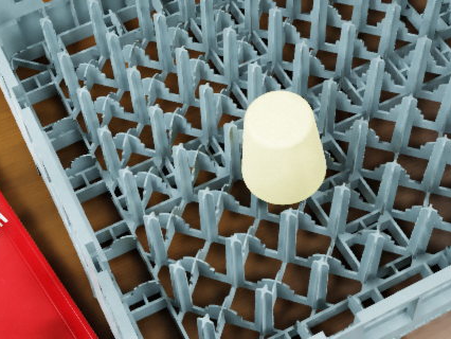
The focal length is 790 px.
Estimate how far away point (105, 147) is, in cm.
73.3
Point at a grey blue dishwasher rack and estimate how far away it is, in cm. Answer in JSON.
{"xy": [4, 23], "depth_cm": 84.8}
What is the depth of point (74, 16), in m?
0.887
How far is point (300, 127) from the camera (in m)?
0.634
